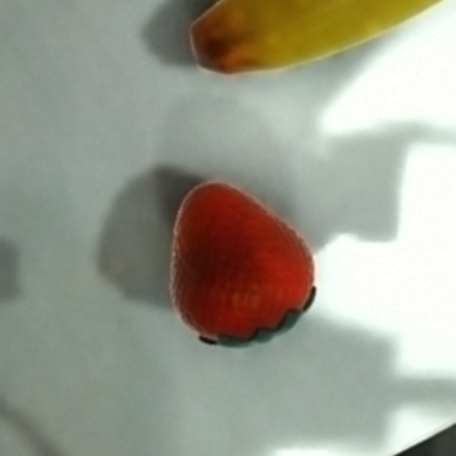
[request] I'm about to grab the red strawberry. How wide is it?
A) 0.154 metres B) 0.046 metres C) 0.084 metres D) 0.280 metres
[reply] B
